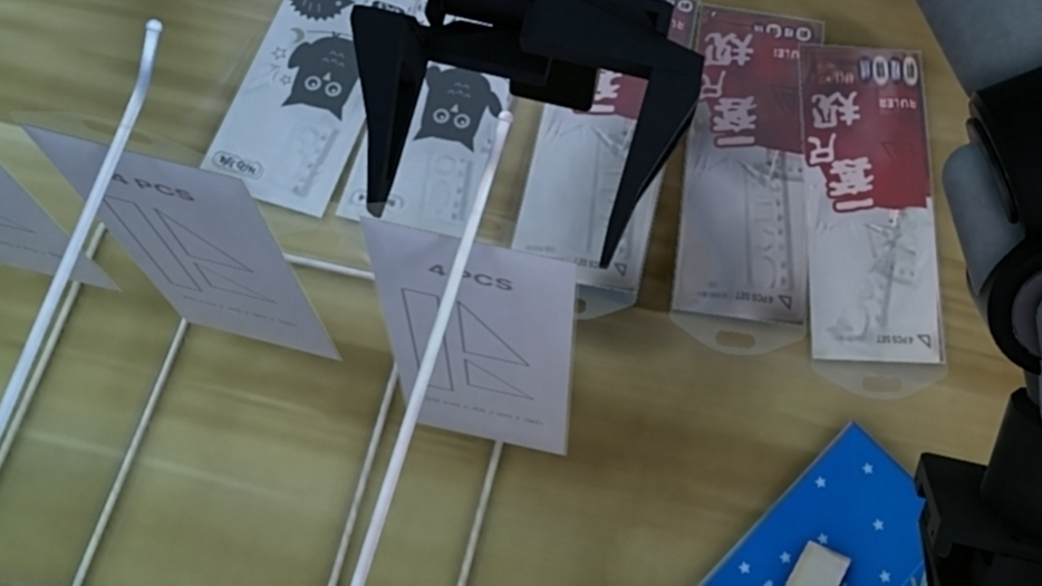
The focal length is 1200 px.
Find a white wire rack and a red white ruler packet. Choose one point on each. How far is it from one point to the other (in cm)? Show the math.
White wire rack: at (115, 149), depth ≈ 40.0 cm
Red white ruler packet: at (857, 152), depth ≈ 75.5 cm
Offset across the image ≈ 30.2 cm
Depth offset = 75.5 - 40.0 = 35.5 cm
Total distance = √(offset across the image² + depth offset²) = √(30.2² + 35.5²) = 46.6 cm
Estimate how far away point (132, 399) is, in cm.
64.9
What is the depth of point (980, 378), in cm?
70.9
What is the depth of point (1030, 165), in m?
0.440
